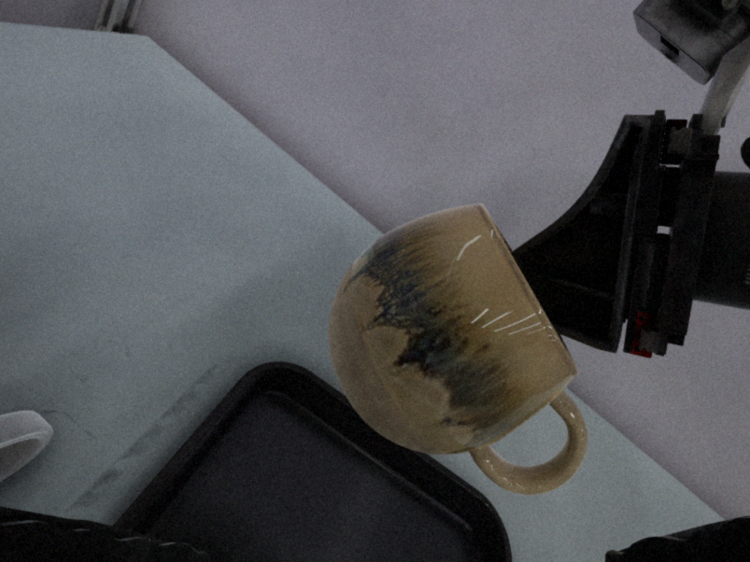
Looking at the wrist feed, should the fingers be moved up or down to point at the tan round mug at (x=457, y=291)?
Up.

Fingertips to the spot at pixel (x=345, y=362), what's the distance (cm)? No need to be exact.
Approximately 8cm.

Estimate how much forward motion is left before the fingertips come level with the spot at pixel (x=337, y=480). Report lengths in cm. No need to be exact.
Approximately 21cm.

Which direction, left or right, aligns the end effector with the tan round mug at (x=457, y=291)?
Right.

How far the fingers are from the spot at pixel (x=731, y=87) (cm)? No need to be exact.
Approximately 18cm.

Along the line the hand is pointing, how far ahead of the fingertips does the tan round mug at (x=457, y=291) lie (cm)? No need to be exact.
Approximately 6cm.

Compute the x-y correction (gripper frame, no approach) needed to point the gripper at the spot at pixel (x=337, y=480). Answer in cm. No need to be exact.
Left by 6cm and down by 11cm.

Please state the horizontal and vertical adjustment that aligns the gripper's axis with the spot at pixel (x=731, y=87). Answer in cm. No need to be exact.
Right by 11cm and up by 12cm.

